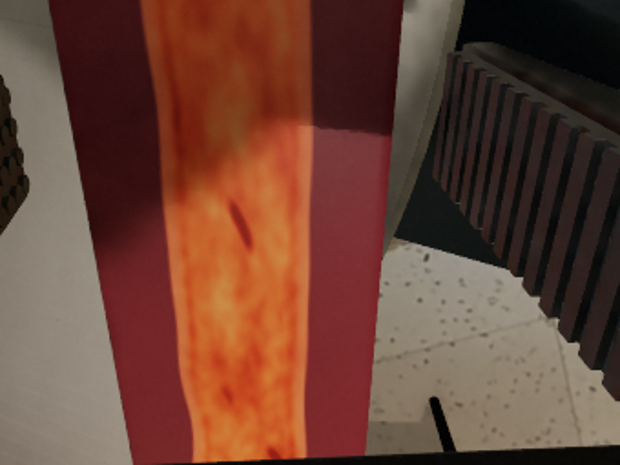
the spot at column 595, row 121 depth estimate = 65 millimetres.
estimated depth of the spot at column 332, row 320 = 126 millimetres.
nearest to cam (the spot at column 287, row 247|the spot at column 535, row 106) = The spot at column 535, row 106.
camera depth of the spot at column 372, row 323 = 128 millimetres.
the spot at column 179, row 279 distance from viewpoint = 116 millimetres.
the spot at column 391, row 217 depth (from camera) = 198 millimetres.
